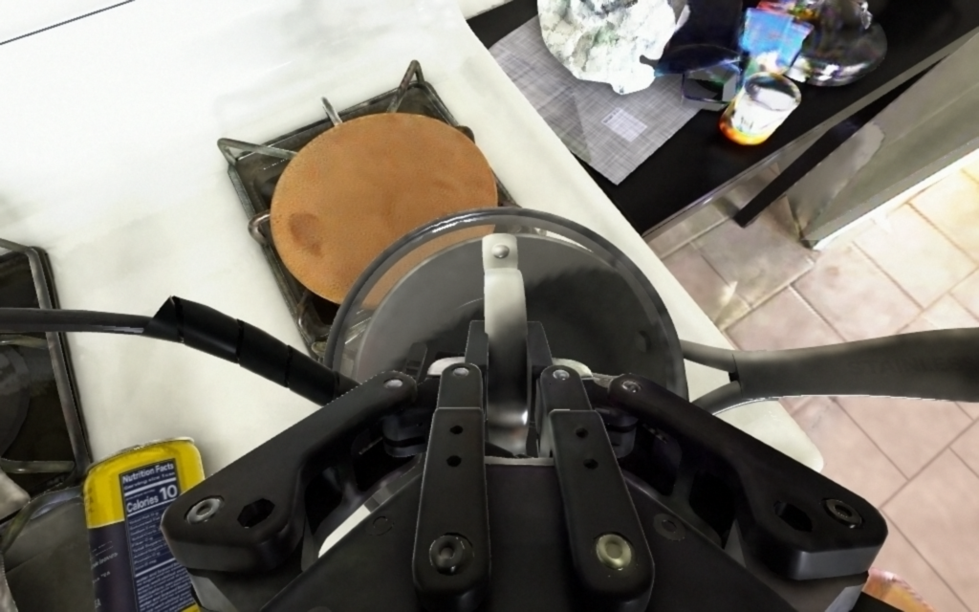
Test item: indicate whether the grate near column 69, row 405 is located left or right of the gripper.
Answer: left
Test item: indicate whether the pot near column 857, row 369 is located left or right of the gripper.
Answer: right
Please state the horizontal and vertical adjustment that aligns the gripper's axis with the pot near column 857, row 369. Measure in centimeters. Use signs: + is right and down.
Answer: (15.5, 1.7)
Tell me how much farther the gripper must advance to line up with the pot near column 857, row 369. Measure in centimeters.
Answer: 0.6
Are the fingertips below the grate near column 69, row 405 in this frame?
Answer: no
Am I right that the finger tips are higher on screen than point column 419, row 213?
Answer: no
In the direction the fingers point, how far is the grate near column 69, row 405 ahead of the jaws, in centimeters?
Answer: 10.1
